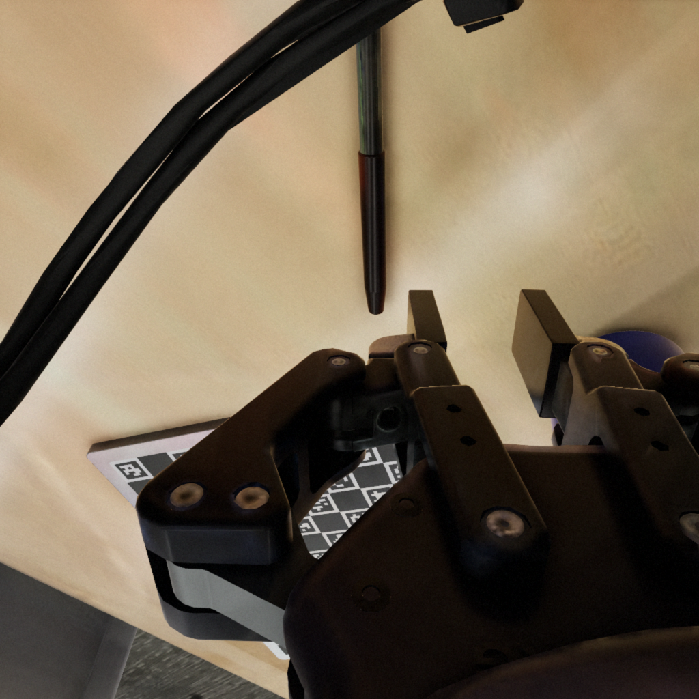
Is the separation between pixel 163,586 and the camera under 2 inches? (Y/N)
N
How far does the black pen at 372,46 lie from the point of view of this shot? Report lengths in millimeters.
~177 millimeters
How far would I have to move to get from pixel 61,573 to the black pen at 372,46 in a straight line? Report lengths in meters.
~0.450 meters
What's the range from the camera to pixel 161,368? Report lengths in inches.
~11.3 inches
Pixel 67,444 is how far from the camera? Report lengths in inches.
~13.1 inches
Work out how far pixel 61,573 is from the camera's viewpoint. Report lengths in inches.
~17.3 inches
